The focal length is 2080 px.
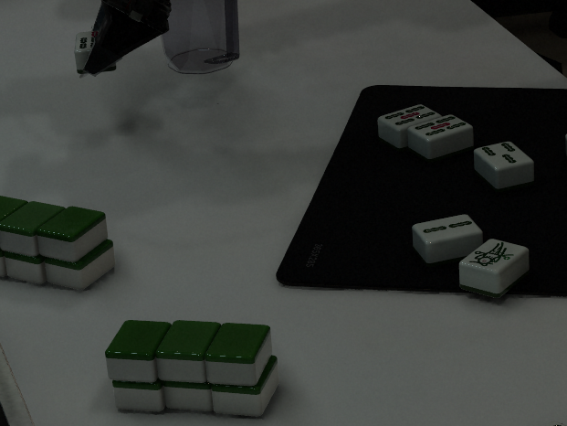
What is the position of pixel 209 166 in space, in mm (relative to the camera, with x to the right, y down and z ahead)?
(-60, -38, 1705)

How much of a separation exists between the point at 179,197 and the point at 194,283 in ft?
0.494

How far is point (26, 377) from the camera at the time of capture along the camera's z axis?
141.9 centimetres

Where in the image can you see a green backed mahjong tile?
(237, 405)

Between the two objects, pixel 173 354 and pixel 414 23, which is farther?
pixel 414 23

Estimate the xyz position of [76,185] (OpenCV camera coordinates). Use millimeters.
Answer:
(-168, -23, 1692)

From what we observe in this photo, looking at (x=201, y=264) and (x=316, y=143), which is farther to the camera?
(x=316, y=143)

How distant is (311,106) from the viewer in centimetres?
180.1

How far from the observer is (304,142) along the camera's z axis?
5.691 ft

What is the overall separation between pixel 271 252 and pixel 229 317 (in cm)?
10.0

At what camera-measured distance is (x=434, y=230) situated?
59.45 inches

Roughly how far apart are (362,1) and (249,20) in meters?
0.114

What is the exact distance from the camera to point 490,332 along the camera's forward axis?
56.11 inches

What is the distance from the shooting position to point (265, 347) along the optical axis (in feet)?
4.441

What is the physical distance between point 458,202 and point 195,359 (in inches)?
13.32

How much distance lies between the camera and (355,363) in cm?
140.1

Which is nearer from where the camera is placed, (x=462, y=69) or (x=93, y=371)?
(x=93, y=371)

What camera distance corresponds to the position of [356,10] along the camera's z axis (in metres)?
2.005

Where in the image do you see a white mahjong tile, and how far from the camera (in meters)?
[500, 170], 1.598 meters
